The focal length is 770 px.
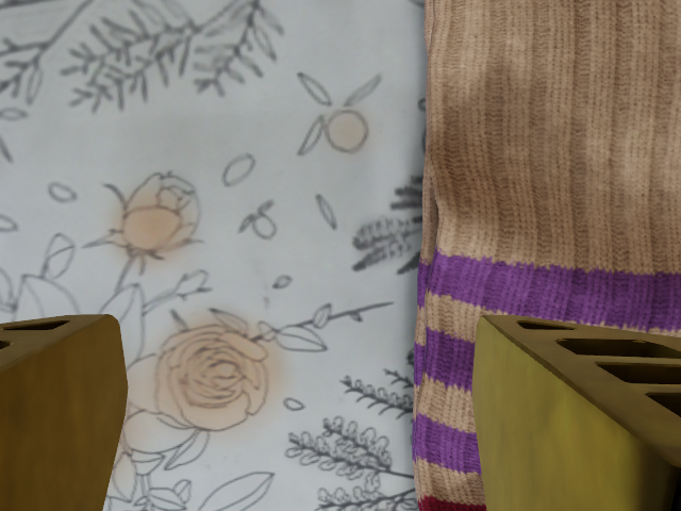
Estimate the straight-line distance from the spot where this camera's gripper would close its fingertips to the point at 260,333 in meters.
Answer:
0.08

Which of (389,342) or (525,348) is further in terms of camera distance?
(389,342)

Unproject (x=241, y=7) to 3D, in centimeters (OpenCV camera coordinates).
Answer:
(-2.1, -5.3, 16.7)

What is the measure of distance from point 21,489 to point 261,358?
11.0 cm

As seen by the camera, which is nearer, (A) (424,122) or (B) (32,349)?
(B) (32,349)

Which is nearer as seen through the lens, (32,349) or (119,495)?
(32,349)

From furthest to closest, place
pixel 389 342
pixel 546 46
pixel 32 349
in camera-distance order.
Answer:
pixel 389 342
pixel 546 46
pixel 32 349

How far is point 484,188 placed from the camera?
0.16 metres

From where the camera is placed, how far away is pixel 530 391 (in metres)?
0.07

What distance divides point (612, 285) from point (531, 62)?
50 mm

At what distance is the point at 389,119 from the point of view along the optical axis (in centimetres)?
17.2

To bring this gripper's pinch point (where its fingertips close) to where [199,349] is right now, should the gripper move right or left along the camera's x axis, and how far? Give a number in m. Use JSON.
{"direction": "left", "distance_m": 0.027}

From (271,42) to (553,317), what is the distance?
0.09m

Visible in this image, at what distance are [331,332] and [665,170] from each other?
0.08 meters

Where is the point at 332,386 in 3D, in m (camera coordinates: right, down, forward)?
(-0.002, 0.031, 0.184)

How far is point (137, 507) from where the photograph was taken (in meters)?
0.19

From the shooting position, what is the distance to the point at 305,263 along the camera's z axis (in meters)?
0.18

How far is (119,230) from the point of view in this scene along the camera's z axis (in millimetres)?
175

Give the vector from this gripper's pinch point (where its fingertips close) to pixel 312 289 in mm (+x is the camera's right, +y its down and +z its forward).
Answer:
(0, -6, 73)

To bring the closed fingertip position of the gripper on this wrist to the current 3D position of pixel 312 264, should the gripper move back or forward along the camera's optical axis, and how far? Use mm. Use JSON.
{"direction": "forward", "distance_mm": 72}

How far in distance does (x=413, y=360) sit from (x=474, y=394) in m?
0.08

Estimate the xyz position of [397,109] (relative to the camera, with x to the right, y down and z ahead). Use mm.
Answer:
(13, -33, 172)

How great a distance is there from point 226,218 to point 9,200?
0.05 metres

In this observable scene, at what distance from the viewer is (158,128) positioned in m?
0.17

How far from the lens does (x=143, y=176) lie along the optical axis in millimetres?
173

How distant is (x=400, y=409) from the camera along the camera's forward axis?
7.29 inches

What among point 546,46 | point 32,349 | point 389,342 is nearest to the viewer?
point 32,349
